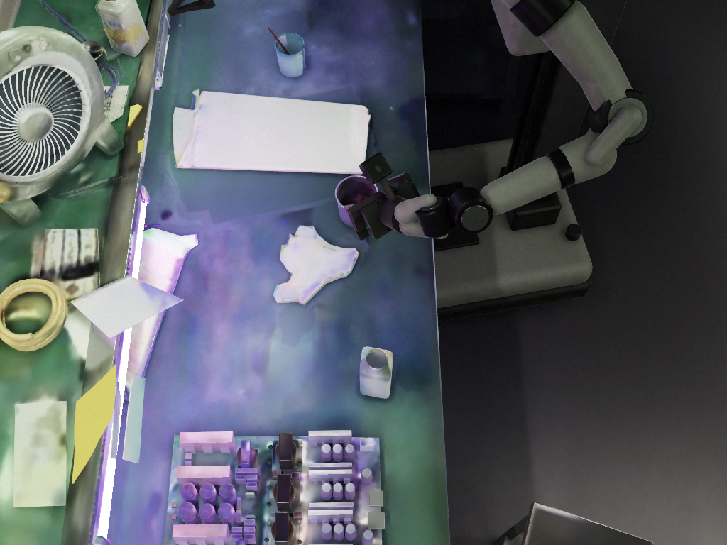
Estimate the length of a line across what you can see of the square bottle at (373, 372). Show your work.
Real size ≈ 5.3 cm
Edge pixels: (360, 371), (391, 374)
Size in pixels = √((391 - 360)² + (374 - 371)²) = 31 px
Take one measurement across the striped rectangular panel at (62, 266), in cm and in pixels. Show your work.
Real size ≈ 8.7 cm
Edge pixels: (41, 266), (99, 266)
Size in pixels = 99 - 41 = 58 px
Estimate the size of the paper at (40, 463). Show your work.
Real size ≈ 14.2 cm
Edge pixels: (40, 402), (40, 506)
Size in pixels = 506 - 402 = 104 px
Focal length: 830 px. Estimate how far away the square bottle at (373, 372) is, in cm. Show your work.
Depth = focal length · real size / size in pixels = 830 · 5.3 / 31 = 141.9 cm
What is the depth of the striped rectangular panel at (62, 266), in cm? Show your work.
Depth = focal length · real size / size in pixels = 830 · 8.7 / 58 = 124.5 cm
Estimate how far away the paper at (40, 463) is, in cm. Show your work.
Depth = focal length · real size / size in pixels = 830 · 14.2 / 104 = 113.3 cm
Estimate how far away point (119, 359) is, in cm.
122.7
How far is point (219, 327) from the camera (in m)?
1.52
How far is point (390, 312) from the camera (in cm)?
153.3
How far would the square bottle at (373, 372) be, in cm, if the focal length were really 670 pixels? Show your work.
Depth = focal length · real size / size in pixels = 670 · 5.3 / 31 = 114.5 cm
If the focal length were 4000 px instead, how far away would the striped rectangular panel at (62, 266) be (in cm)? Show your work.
Depth = focal length · real size / size in pixels = 4000 · 8.7 / 58 = 600.0 cm
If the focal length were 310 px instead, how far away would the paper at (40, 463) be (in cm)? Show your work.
Depth = focal length · real size / size in pixels = 310 · 14.2 / 104 = 42.3 cm
